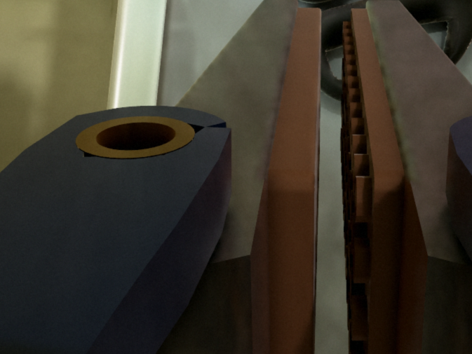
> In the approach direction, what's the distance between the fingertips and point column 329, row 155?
15.8 centimeters.
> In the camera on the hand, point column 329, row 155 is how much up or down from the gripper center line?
7.6 centimeters down.
